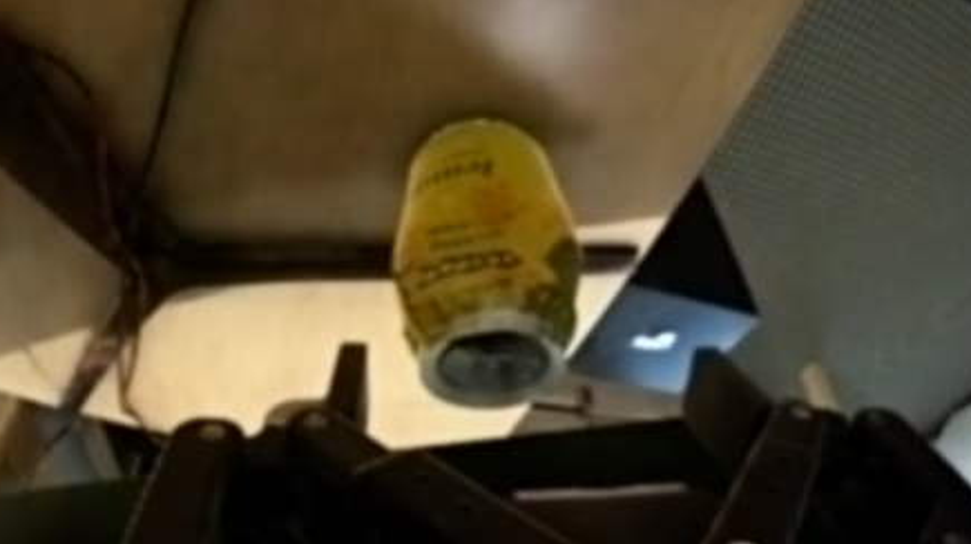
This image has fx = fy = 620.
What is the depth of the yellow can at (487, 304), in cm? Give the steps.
Physical size ~ 12.5 cm
Endpoints: (487, 120), (487, 410)
Apparent size = 410 - 120 = 290 px
Distance from the camera = focal length * physical size / apparent size = 620 * 12.5 / 290 = 26.7 cm
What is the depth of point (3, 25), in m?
0.243
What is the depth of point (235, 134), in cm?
29.5
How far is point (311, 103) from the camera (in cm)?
28.3
